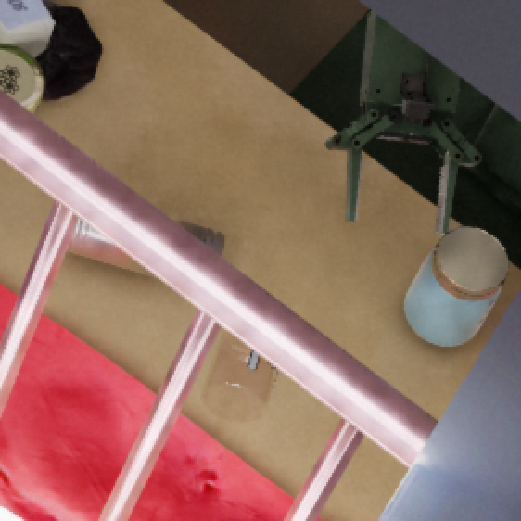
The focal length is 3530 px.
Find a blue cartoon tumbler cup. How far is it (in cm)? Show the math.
Position in the image: (445, 293)
Edges: (425, 339), (488, 233)
Size in the image = √((488 − 425)² + (339 − 233)²) = 123 px
Physical size ≈ 12.9 cm
Distance from the camera = focal length × physical size ÷ size in the image = 3530 × 12.9 ÷ 123 = 370.2 cm
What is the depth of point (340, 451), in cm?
258.3
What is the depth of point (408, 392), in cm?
362.7
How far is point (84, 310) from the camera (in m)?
3.567
